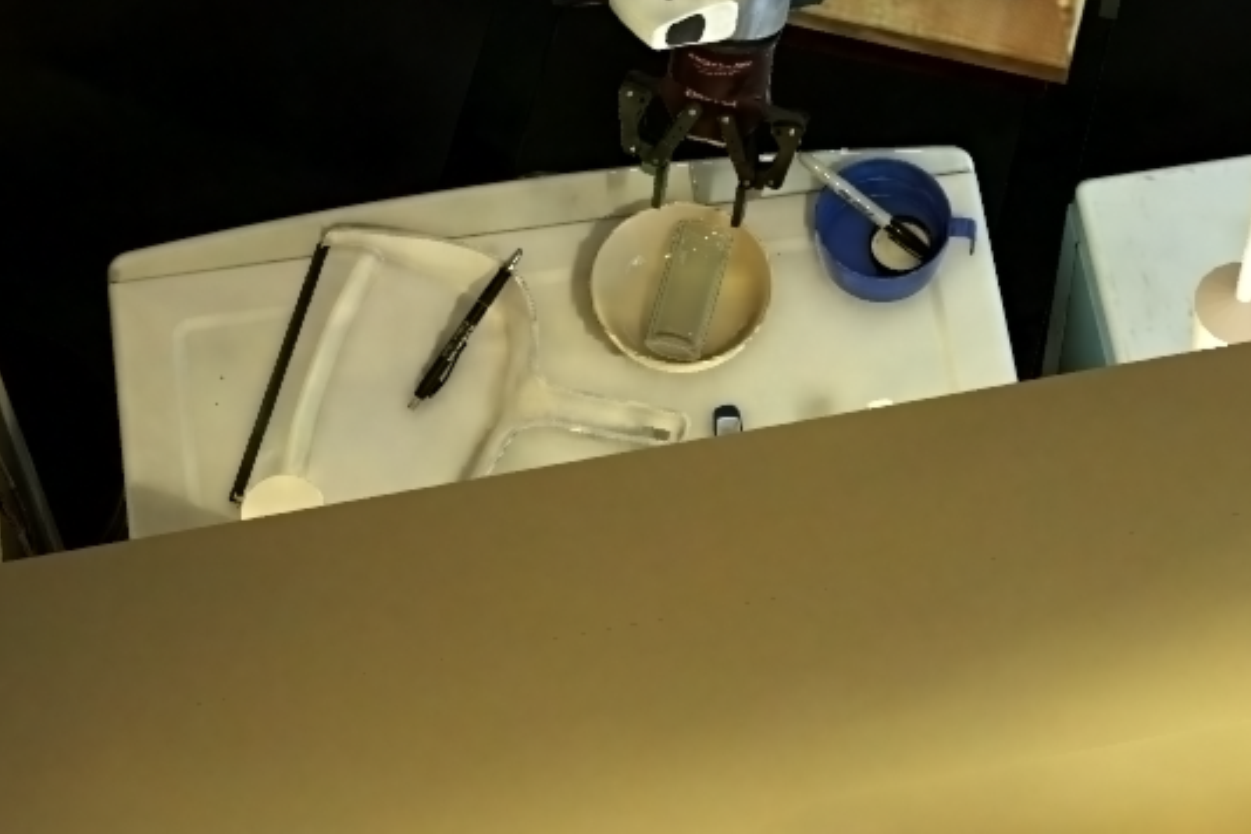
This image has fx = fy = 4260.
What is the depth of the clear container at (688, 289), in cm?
324.7
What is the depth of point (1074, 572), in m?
1.760
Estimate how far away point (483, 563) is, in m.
1.633
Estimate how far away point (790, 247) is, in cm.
331.8
